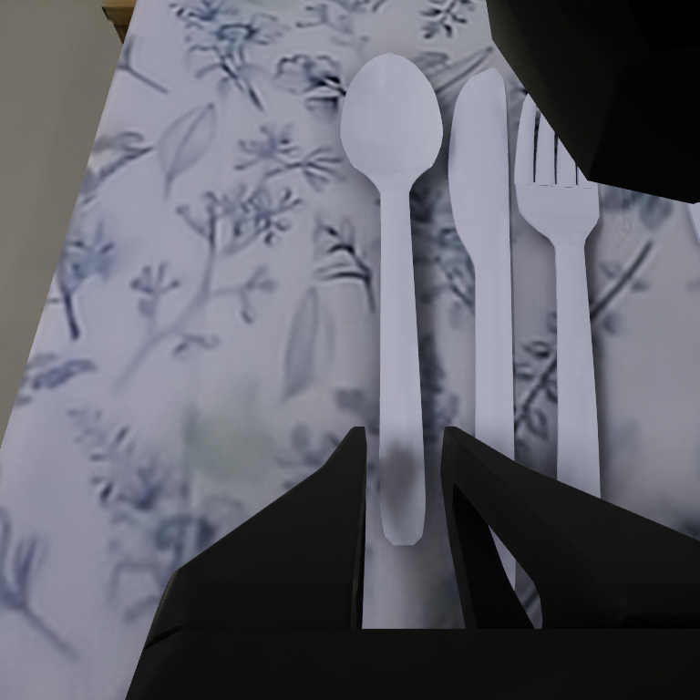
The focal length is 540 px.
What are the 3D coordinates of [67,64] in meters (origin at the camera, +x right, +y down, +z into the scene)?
(-0.627, -0.635, 1.190)

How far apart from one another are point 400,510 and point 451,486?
0.022 m

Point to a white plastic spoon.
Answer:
[392,91]

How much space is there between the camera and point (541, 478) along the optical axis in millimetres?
87

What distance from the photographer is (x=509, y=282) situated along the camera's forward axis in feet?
0.521

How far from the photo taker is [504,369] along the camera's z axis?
0.149 m

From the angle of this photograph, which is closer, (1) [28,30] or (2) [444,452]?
(2) [444,452]

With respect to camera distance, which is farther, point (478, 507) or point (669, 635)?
point (478, 507)

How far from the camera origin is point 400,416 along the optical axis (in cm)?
14.1

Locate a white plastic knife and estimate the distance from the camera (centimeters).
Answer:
[475,201], 16.8 centimeters

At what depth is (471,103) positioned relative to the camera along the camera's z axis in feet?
0.594

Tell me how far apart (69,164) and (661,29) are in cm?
128.1

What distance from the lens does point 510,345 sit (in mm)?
152

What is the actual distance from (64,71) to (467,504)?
1.411m

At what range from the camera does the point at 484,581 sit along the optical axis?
0.105m

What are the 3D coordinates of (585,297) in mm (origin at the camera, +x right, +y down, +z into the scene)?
(65, -15, 149)

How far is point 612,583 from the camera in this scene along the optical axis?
53mm

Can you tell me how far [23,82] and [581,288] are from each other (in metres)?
1.408

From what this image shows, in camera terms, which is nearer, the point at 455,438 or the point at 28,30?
the point at 455,438
